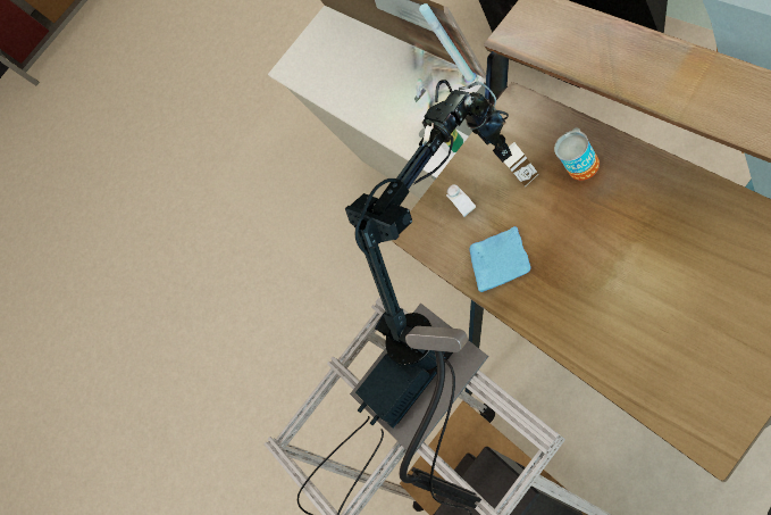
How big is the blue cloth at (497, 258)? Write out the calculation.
Real size ≈ 10.8 cm
Endpoints: (473, 269), (524, 248)
Size in the image = √((524 − 473)² + (269 − 248)²) = 55 px
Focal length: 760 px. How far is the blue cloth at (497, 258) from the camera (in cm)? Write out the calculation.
Depth = focal length × real size ÷ size in the image = 760 × 10.8 ÷ 55 = 149.2 cm
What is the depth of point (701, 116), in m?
1.325
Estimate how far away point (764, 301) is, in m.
1.236
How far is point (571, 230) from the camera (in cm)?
146.1
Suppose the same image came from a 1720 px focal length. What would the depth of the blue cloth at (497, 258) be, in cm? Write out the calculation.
Depth = focal length × real size ÷ size in the image = 1720 × 10.8 ÷ 55 = 337.7 cm
